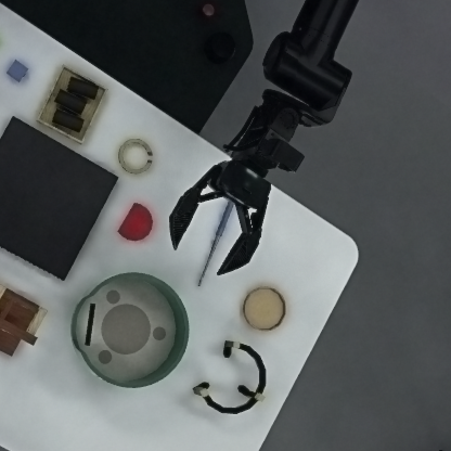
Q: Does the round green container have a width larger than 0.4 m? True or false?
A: false
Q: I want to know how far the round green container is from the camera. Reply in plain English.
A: In camera coordinates, the round green container has a depth of 1.3 m.
